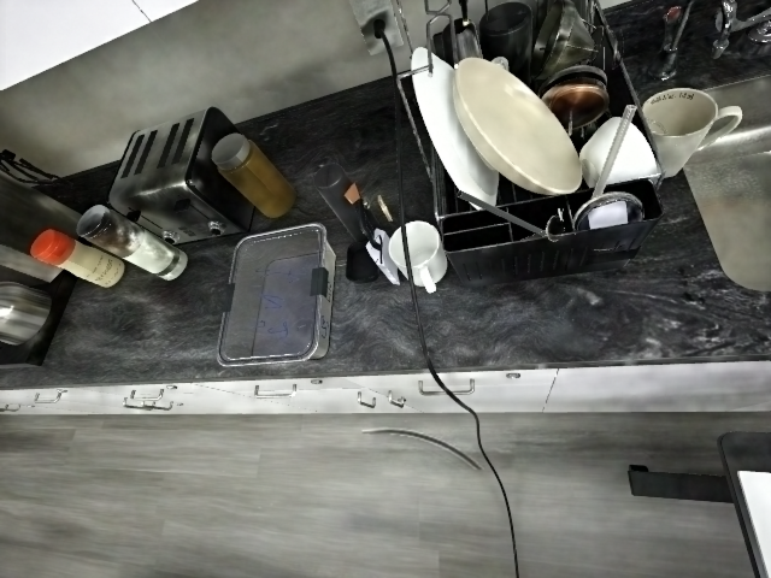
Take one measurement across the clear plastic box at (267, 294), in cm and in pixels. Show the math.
Physical size: about 20.9 cm
Edges: (226, 291), (333, 299)
Size in the image = sqrt((333 - 226)^2 + (299 - 291)^2) = 107 px
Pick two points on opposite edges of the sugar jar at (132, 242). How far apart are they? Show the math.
Physical size: about 7.9 cm
Edges: (125, 258), (141, 226)
Size in the image = sqrt((141 - 125)^2 + (258 - 226)^2) = 36 px
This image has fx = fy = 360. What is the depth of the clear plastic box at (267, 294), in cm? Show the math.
Depth = focal length * physical size / size in the image = 360 * 20.9 / 107 = 70.3 cm
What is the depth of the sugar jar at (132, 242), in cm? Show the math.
Depth = focal length * physical size / size in the image = 360 * 7.9 / 36 = 79.0 cm
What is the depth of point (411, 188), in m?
0.770
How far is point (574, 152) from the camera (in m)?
0.531
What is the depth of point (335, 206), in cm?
64.2
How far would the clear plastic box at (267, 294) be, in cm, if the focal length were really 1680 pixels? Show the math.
Depth = focal length * physical size / size in the image = 1680 * 20.9 / 107 = 328.1 cm
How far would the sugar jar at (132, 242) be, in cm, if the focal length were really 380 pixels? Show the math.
Depth = focal length * physical size / size in the image = 380 * 7.9 / 36 = 83.4 cm
